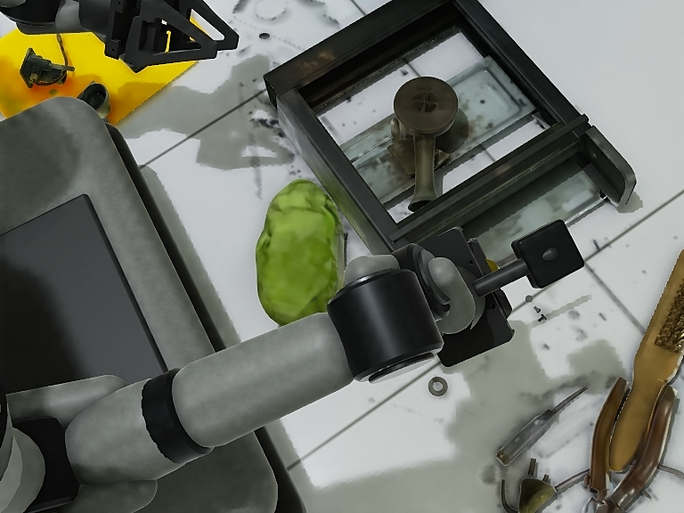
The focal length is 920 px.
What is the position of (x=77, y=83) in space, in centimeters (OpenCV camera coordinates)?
(-32.8, -21.5, 113.9)

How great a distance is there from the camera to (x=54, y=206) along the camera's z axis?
0.842 m

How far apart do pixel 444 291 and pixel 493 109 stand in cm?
47.0

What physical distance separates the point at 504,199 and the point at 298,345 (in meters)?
0.490

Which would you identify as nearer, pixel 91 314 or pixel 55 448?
pixel 55 448

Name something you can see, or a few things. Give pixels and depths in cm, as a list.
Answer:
- olive power plug (533, 500): 87.8 cm
- brown handled pliers (598, 451): 89.2 cm
- screwdriver (509, 454): 90.4 cm

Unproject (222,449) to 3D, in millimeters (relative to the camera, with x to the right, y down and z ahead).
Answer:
(-97, 156, 744)

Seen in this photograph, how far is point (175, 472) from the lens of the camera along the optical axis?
73.7 centimetres

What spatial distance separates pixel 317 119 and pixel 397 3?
0.577ft

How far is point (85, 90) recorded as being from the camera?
3.631 ft

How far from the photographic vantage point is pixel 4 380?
0.773m

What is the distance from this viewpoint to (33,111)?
889 millimetres

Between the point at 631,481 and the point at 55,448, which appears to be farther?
the point at 631,481

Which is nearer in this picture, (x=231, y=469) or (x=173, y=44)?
(x=231, y=469)

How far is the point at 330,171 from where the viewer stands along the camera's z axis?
98.7 cm

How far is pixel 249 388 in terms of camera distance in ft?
1.974

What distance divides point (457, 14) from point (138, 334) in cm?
58.4

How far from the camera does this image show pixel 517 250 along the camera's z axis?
28.03 inches
